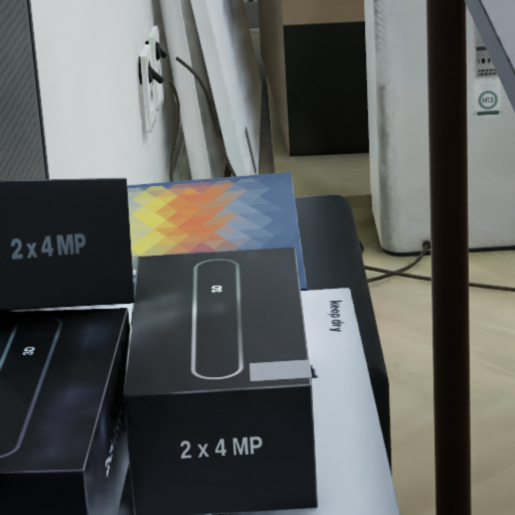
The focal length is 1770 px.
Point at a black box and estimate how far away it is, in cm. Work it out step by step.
Position in the image: (235, 447)
Edge pixels: (123, 388), (311, 377)
Apparent span = √((311 - 123)² + (388 - 377)²) = 188 px
Actual span ≈ 10.1 cm
Depth = focal length × actual span / apparent span = 1770 × 10.1 / 188 = 95.1 cm
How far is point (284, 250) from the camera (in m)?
1.12
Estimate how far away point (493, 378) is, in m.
2.33
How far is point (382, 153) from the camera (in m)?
2.70
